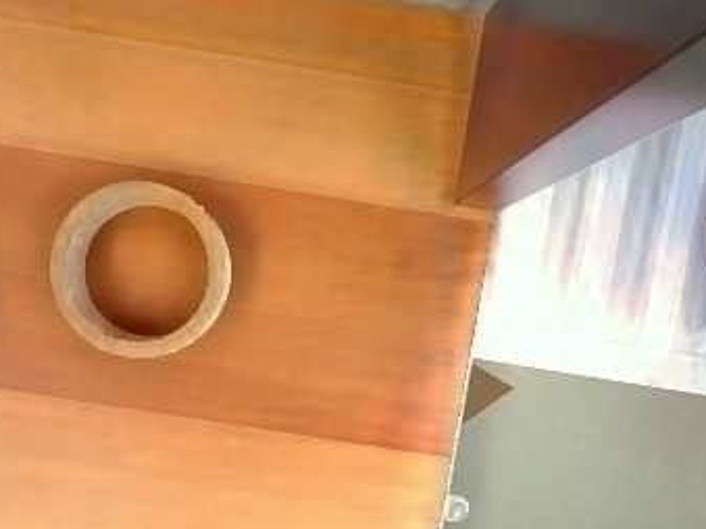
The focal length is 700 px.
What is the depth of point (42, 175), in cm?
17.0
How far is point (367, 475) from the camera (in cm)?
17.6
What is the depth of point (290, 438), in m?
0.175
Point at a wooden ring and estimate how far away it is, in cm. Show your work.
Position in the image: (71, 292)
Edges: (76, 206), (202, 332)
Span in pixels = √((202 - 76)² + (332 - 206)²) = 178 px
True span ≈ 4.0 cm
Distance from the camera = focal length · true span / span in pixels = 700 · 4.0 / 178 = 15.7 cm
